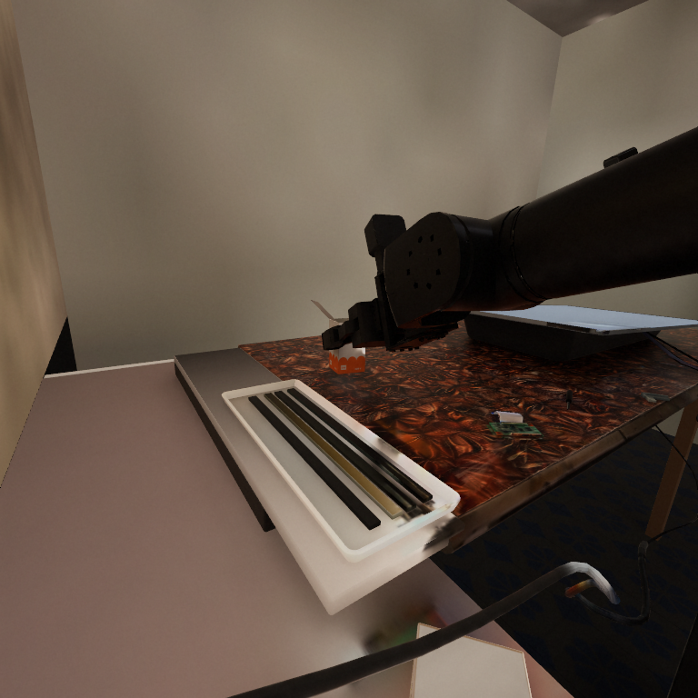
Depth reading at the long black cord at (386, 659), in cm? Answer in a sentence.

It's about 10.3 cm away.

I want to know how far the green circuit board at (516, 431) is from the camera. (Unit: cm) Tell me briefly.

Around 46.6 cm.

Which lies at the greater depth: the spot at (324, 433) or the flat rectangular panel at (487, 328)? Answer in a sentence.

The flat rectangular panel at (487, 328) is more distant.

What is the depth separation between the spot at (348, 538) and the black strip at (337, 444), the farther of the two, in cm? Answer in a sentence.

The black strip at (337, 444) sits 12.5 cm further back.

